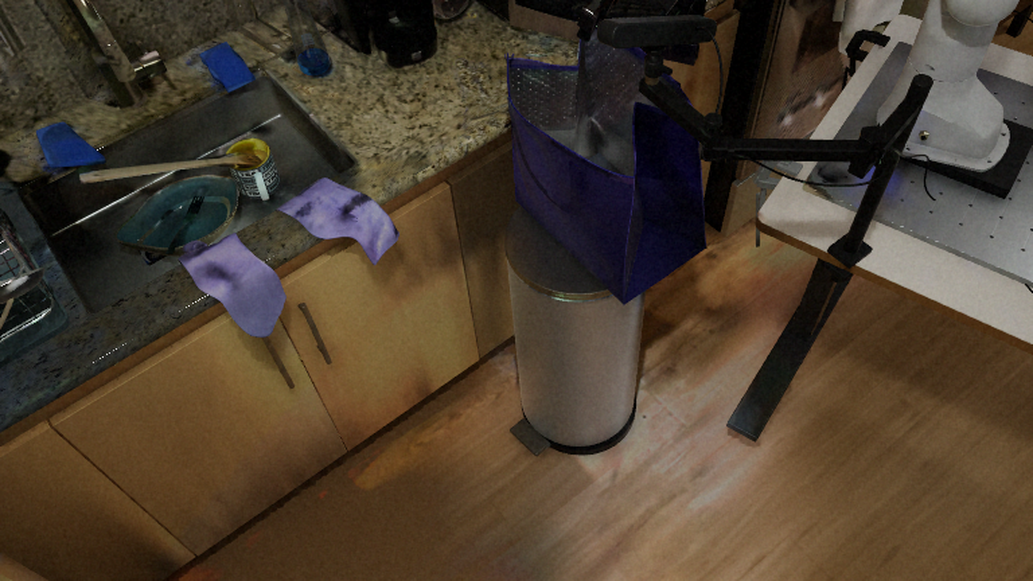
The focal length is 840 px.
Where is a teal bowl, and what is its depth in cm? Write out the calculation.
Location: (152, 213)
Edges: (117, 241), (237, 195)
Span in pixels = √((237 - 117)² + (241 - 195)²) = 129 px
True span ≈ 23.1 cm
Depth = focal length × true span / span in pixels = 840 × 23.1 / 129 = 150.4 cm
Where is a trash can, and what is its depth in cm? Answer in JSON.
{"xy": [558, 315], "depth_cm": 163.5}
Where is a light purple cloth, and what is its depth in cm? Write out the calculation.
Location: (351, 219)
Edges: (297, 193), (395, 242)
Span in pixels = √((395 - 297)² + (242 - 193)²) = 110 px
True span ≈ 18.9 cm
Depth = focal length × true span / span in pixels = 840 × 18.9 / 110 = 144.3 cm
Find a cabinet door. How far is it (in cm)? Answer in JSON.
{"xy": [234, 420], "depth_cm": 165.3}
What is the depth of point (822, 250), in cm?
141.8
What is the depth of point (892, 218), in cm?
143.2
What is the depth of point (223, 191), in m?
1.63
